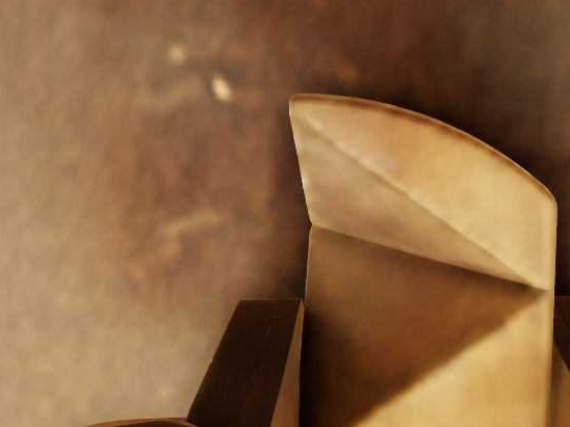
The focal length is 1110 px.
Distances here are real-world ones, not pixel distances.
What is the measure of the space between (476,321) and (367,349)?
0.039ft

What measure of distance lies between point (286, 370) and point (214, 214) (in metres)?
0.029

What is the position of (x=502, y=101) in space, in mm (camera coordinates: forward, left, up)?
(119, -24, 12)

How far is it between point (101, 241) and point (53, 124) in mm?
14

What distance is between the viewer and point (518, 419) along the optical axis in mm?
102

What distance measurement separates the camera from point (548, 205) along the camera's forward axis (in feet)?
0.319

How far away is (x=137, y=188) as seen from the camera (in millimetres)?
125

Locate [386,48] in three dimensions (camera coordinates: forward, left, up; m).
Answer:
(0.119, -0.011, 0.018)

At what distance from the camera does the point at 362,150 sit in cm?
9.8

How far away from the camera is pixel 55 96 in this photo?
0.404 ft

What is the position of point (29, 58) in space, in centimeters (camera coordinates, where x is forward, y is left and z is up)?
(12.3, 2.7, 1.7)

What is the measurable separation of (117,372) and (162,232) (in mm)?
18

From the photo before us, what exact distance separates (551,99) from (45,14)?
0.181 feet

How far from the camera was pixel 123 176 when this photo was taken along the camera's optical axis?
12.5cm

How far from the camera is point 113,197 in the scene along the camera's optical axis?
0.125m

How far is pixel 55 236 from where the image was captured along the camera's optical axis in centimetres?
12.7

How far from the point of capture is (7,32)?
4.81 inches
